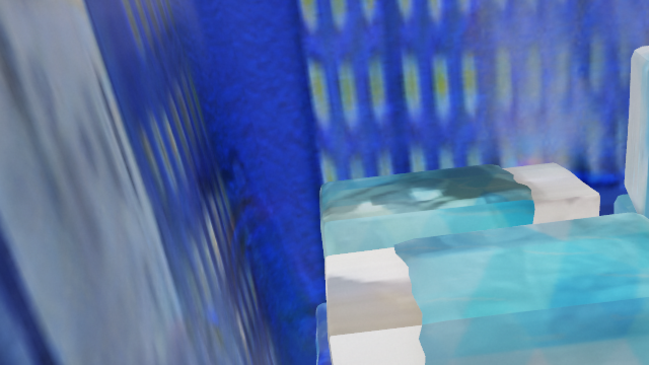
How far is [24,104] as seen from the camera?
4.87 inches

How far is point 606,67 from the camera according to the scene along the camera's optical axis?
0.363 meters

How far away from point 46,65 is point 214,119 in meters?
0.182

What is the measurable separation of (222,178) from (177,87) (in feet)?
0.224

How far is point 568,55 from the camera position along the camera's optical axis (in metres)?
0.360

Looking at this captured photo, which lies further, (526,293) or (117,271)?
(526,293)

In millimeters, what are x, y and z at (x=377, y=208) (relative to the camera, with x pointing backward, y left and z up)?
(-278, -26, -13)

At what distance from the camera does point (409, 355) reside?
0.191 m

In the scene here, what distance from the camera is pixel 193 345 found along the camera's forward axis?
20.0cm

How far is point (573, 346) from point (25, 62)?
0.181 m

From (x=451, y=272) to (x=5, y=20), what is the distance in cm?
16.2

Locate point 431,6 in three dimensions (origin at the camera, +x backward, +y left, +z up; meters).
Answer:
(-0.351, -0.066, 0.109)

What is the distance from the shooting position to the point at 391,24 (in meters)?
0.354

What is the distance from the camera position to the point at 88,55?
0.536 ft

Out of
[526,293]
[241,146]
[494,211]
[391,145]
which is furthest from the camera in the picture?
[391,145]

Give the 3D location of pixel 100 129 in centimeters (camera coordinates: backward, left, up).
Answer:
(-16.0, 6.3, 1.5)

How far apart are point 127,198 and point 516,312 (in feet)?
0.421

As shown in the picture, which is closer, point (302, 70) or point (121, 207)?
point (121, 207)

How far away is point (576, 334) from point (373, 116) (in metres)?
0.211

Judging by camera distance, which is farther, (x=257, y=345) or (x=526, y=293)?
(x=257, y=345)

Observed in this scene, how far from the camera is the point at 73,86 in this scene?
0.149 metres

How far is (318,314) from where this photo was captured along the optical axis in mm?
364

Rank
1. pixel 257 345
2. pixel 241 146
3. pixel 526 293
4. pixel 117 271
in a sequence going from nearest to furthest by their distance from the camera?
pixel 117 271
pixel 526 293
pixel 257 345
pixel 241 146
